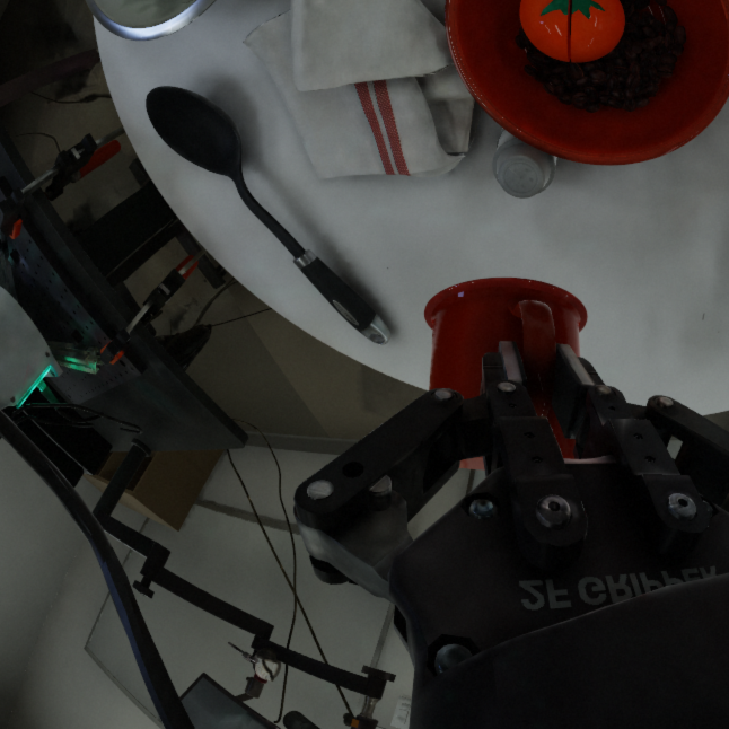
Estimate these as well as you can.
1. How far into the scene is the black serving spoon located at (198, 120), counting from the camera? No need to be exact.
32 cm
2. Which one is deeper in the image, the grey shaker located at (529, 163) or the toy tomato located at (572, 26)?
the grey shaker
3. In terms of distance to the camera, which is greater: point (45, 391) or the red bowl located at (710, 8)?
point (45, 391)
4. Does the camera see point (260, 80) from a shorter distance than the white towel located at (340, 80)?
no
